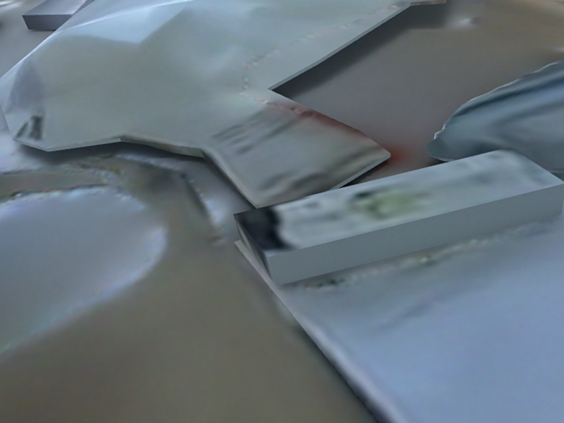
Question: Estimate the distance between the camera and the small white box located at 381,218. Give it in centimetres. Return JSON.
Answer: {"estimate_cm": 13.4}

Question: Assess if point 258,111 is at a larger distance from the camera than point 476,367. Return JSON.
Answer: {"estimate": true}

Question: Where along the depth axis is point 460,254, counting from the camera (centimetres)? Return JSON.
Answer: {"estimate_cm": 13.5}

